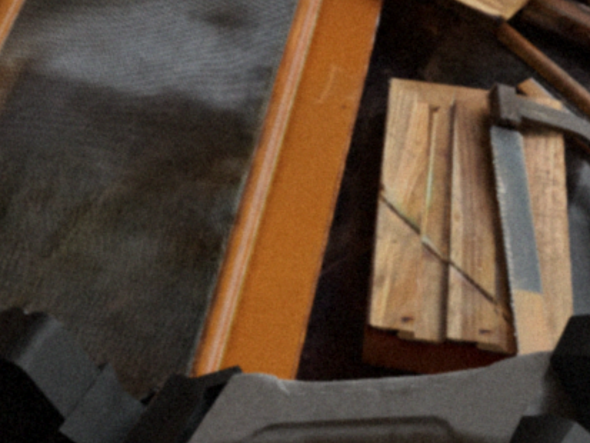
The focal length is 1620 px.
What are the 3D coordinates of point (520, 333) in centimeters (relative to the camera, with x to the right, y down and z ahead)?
(16.0, 7.9, 115.5)

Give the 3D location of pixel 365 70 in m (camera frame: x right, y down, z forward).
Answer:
(0.058, -0.125, 1.351)

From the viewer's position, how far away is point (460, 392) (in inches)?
26.94

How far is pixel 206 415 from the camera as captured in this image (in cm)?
76.8

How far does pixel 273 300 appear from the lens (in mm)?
1165

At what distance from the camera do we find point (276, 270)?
118.6 cm

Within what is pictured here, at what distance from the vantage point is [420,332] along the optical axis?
1153 mm

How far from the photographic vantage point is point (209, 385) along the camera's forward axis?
0.79 m

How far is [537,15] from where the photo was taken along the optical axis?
1454mm

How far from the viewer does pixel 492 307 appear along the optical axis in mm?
1169

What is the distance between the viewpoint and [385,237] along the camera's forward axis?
120.4 cm
